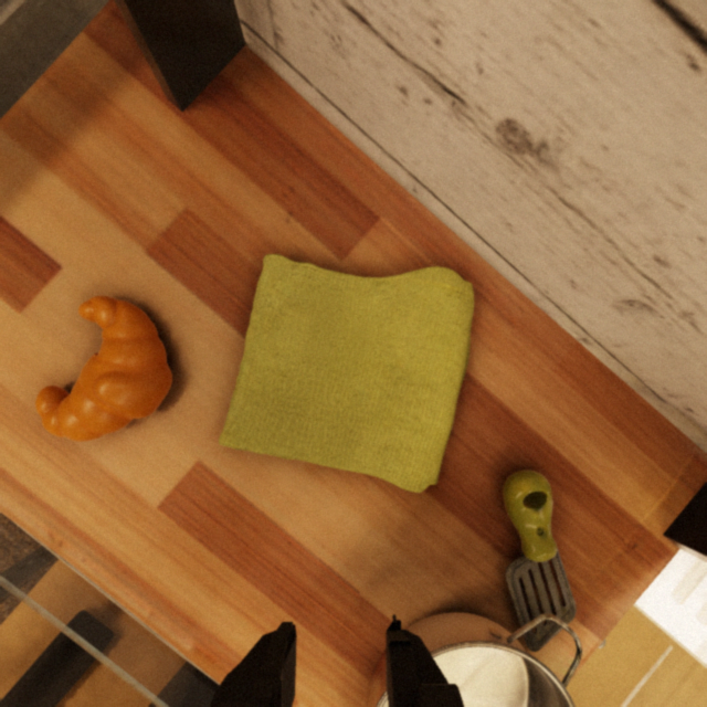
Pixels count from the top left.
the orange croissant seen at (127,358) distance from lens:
16 cm.
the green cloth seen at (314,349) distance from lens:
17 cm.
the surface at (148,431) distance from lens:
18 cm.
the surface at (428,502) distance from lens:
19 cm.
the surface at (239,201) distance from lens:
18 cm.
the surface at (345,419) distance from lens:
17 cm.
